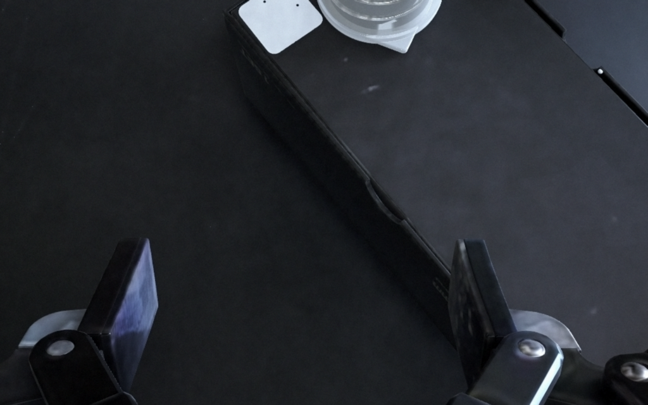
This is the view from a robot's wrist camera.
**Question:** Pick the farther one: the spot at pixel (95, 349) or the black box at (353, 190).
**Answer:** black box at (353, 190)

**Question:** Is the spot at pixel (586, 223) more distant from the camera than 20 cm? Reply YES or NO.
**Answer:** YES

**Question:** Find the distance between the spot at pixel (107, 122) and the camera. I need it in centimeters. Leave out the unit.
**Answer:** 35.5

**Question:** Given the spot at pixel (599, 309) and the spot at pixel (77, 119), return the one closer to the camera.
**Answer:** spot at pixel (599, 309)

